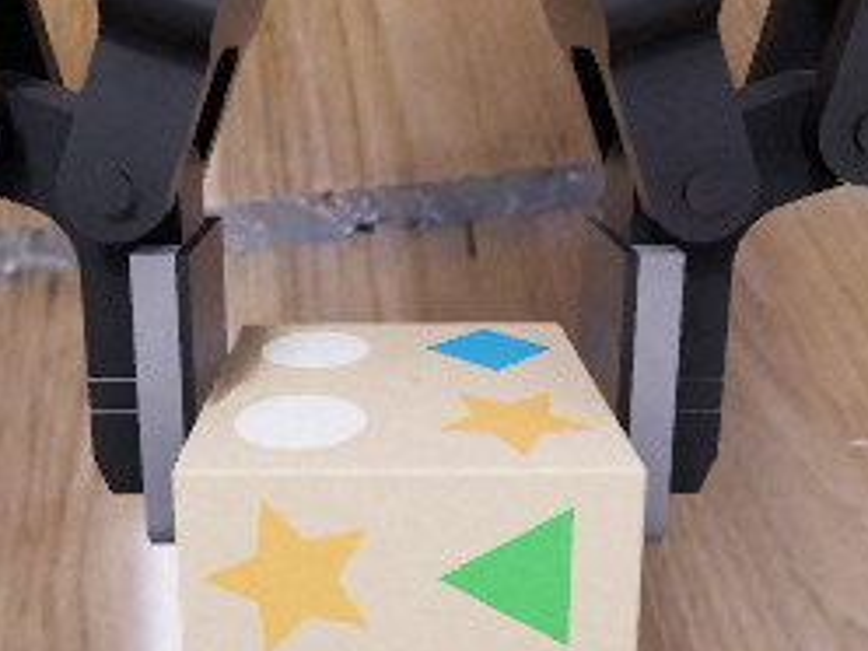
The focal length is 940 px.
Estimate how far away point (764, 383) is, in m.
0.276
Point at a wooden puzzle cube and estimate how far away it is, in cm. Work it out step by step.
Pixel: (467, 642)
Opposite edges: (179, 596), (640, 596)
Apparent span = 640 - 179 = 461 px
Actual span ≈ 4.8 cm
Distance = focal length × actual span / apparent span = 940 × 4.8 / 461 = 9.8 cm
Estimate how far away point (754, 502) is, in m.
0.256
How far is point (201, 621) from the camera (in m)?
0.098
